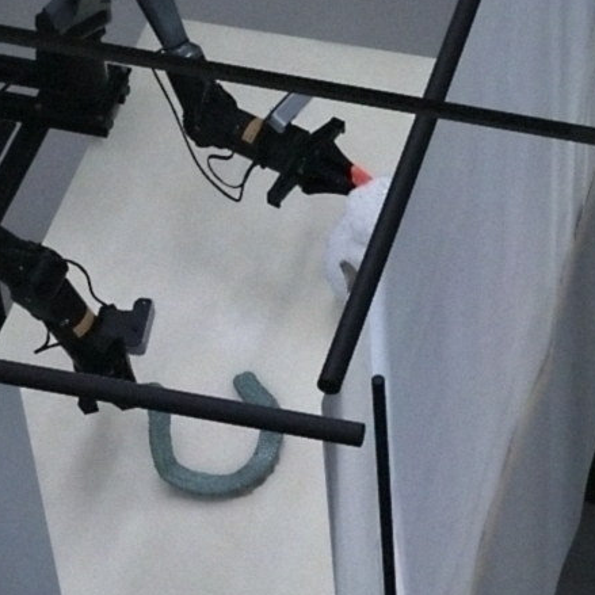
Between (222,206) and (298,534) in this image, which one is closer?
(298,534)

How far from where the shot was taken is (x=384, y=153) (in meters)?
3.994

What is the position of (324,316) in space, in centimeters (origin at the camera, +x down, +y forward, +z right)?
(2.6, 379.4, 3.6)

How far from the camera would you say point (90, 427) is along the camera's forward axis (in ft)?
12.098

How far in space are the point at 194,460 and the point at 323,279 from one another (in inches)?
13.76

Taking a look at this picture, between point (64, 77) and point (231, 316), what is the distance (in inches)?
18.21

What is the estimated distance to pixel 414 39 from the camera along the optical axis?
5.235 meters

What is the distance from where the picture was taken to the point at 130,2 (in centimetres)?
535.1

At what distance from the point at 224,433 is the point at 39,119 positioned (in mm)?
650

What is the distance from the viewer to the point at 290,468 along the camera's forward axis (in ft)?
11.885

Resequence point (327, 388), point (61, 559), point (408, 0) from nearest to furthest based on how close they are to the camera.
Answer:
point (327, 388) < point (61, 559) < point (408, 0)

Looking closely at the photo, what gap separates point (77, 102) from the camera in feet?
13.230

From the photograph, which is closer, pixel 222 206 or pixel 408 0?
pixel 222 206

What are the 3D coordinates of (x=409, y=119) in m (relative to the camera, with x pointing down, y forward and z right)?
(-0.255, 4.037, 0.161)

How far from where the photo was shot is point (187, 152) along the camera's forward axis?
4019 millimetres

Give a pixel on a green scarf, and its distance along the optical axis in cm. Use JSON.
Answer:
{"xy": [259, 456], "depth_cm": 361.1}

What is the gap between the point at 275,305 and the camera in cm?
381.2

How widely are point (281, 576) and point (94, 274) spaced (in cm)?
58.5
